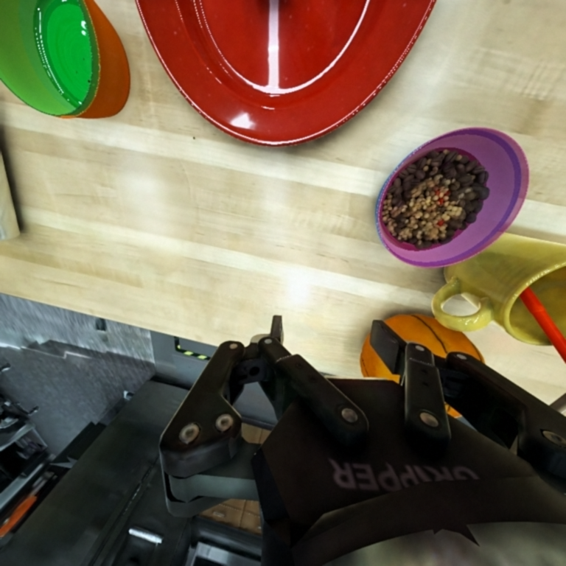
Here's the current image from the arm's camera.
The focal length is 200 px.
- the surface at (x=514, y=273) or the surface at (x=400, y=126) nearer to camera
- the surface at (x=514, y=273)
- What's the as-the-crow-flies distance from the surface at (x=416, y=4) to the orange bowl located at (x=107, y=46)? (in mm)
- roughly 270 millimetres
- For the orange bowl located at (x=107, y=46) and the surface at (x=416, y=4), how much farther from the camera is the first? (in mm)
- roughly 30 millimetres
